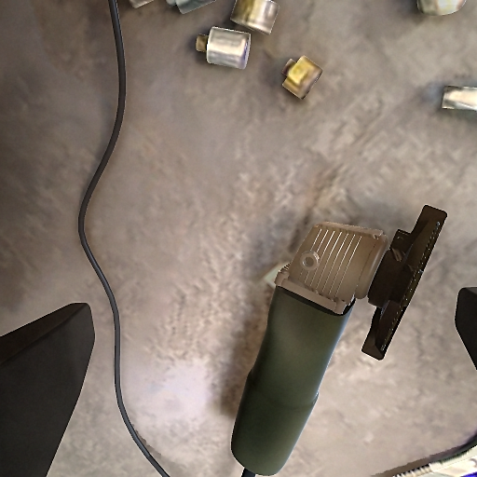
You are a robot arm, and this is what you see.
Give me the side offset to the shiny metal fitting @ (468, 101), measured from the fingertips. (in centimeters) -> Right 16.4 centimeters.
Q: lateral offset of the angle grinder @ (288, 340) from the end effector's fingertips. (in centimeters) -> Right 3.3 centimeters.
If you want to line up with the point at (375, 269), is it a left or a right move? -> Right.
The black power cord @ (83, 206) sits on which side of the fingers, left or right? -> Left.
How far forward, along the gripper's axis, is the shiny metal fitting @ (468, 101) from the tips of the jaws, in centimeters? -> 25.6 centimeters.
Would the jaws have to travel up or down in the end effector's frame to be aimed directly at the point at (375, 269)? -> Down.
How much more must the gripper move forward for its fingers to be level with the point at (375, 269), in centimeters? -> 20.7 centimeters.
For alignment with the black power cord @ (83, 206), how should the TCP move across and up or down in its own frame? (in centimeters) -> Left 14.6 centimeters / down 5.6 centimeters.
